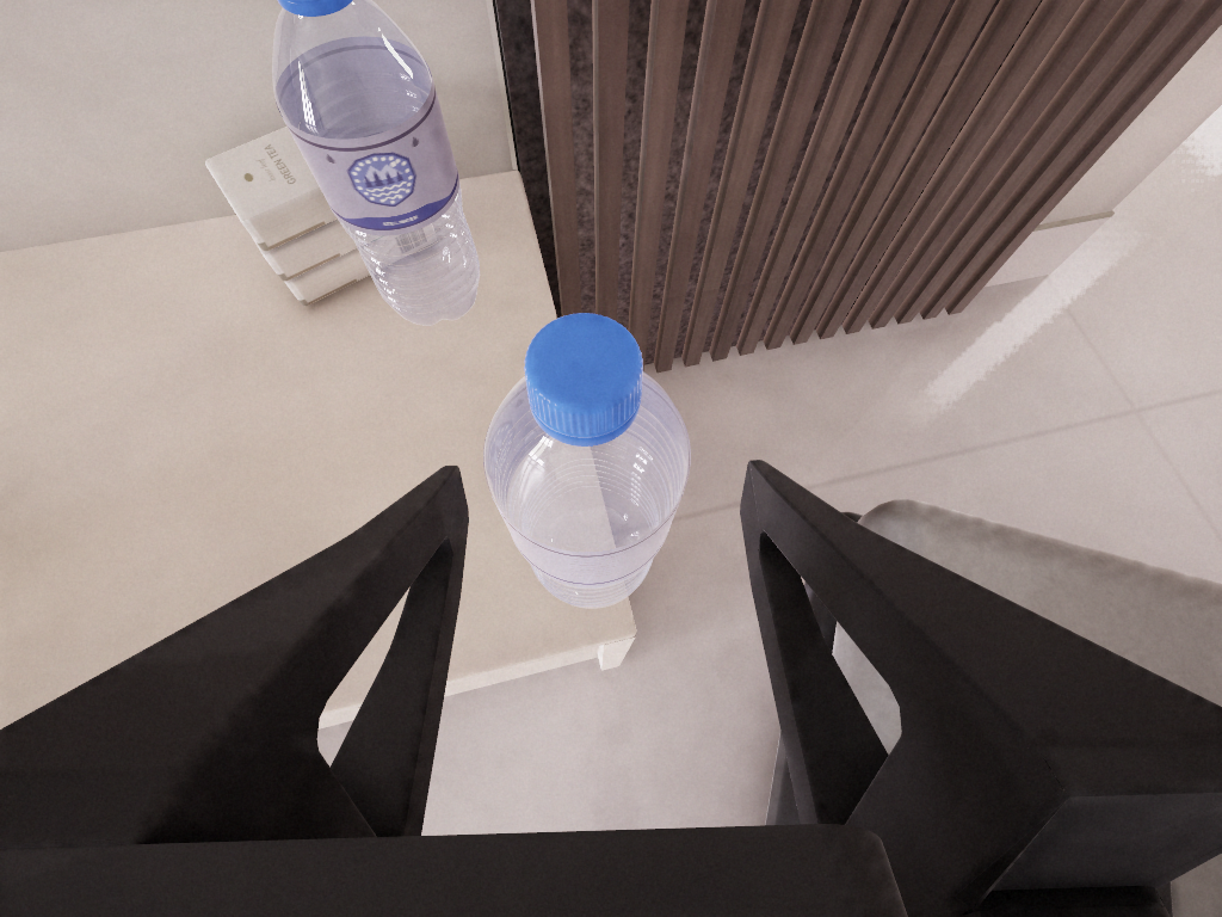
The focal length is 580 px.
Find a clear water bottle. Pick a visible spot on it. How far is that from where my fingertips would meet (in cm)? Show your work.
Where the fingertips would meet: pixel (604, 486), depth ≈ 11.9 cm
Clear water bottle: pixel (622, 499), depth ≈ 16.2 cm
Ahead = object depth - fingertip depth = 16.2 - 11.9 = 4.3 cm
Right of the fingertips ≈ 0.4 cm
Down from the fingertips ≈ 0.6 cm
Straight-line distance = √(ahead² + right² + down²) = √(4.3² + 0.4² + 0.6²) = 4.4 cm
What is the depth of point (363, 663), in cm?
29.4
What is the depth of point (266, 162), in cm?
32.5
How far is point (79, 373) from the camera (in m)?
0.356
